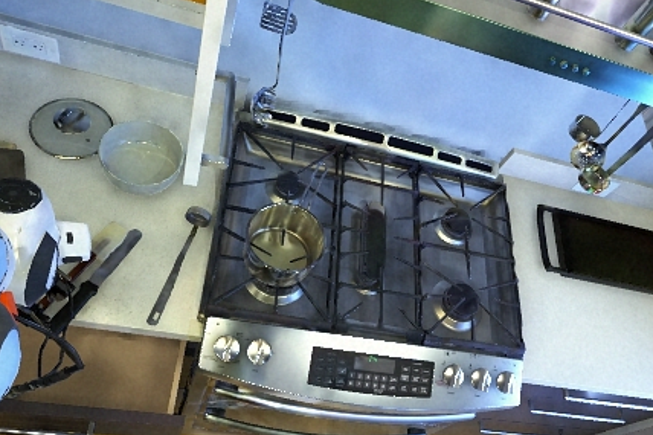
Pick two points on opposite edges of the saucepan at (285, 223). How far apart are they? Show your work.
True size ~ 16.1 cm
Endpoints: (247, 223), (321, 224)
Size in pixels = sqrt((321 - 247)**2 + (224 - 223)**2) = 74 px
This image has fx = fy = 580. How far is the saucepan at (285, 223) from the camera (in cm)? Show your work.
Depth = focal length * true size / size in pixels = 580 * 16.1 / 74 = 126.2 cm
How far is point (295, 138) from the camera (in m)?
1.50
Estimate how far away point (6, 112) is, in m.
1.31
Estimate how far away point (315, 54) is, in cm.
139.3
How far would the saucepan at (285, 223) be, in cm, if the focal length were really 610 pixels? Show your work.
Depth = focal length * true size / size in pixels = 610 * 16.1 / 74 = 132.7 cm
